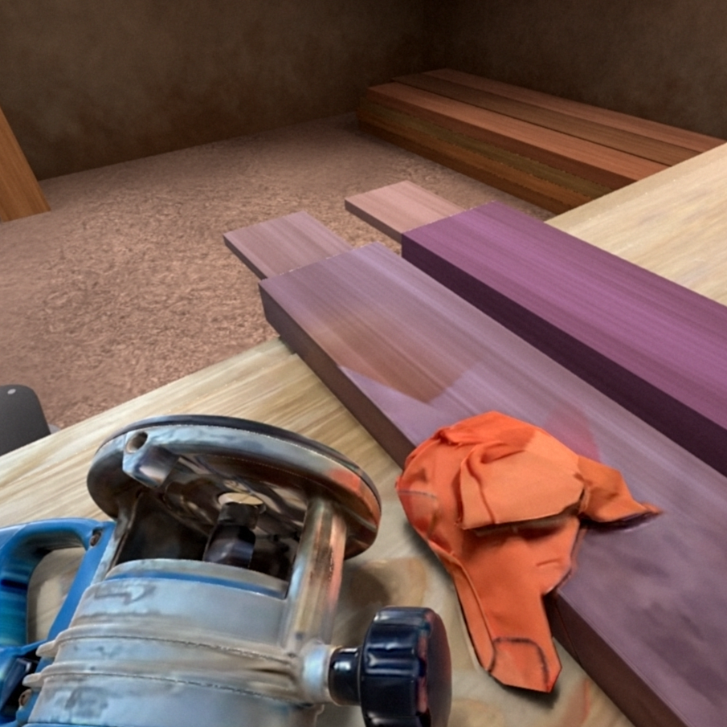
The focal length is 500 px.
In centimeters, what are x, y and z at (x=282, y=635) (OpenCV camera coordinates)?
(-3.0, 10.2, 18.3)

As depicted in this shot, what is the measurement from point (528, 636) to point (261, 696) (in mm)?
135

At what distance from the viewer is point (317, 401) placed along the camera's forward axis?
16.19 inches

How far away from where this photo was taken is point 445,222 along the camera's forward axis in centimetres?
55.3

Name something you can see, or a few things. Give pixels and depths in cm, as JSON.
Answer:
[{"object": "orange cloth", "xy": [477, 515], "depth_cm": 24.5}]

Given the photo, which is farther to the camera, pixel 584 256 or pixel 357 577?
pixel 584 256

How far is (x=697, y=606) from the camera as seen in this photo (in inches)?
9.00

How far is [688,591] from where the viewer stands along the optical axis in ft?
0.768

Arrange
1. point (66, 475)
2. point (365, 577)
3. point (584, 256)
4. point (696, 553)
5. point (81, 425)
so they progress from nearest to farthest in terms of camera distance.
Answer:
point (696, 553) < point (365, 577) < point (66, 475) < point (81, 425) < point (584, 256)

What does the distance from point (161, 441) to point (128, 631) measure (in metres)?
0.068

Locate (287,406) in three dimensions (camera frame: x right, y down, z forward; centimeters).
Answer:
(-6.0, 3.6, 40.8)

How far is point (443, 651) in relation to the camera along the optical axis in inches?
6.87

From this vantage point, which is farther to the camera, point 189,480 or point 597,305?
point 597,305

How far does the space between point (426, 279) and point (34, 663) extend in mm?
382

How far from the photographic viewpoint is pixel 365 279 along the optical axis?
0.470 m

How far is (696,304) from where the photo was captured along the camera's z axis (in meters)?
0.417

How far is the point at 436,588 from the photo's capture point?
286 millimetres

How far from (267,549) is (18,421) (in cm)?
77.5
